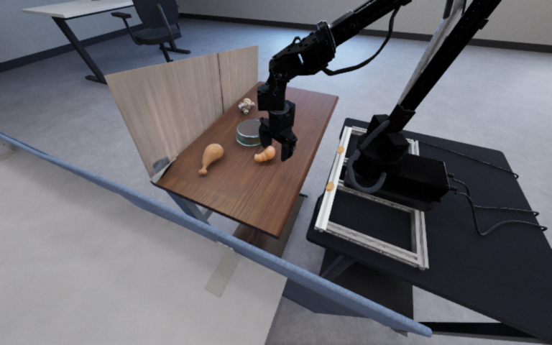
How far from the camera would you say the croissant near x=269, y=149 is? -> approx. 47.2 cm
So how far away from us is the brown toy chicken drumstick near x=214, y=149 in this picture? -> approx. 46.2 cm
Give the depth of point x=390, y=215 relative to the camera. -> approx. 44.2 cm
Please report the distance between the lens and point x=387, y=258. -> approx. 38.0 cm
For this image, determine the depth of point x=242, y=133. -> approx. 51.1 cm
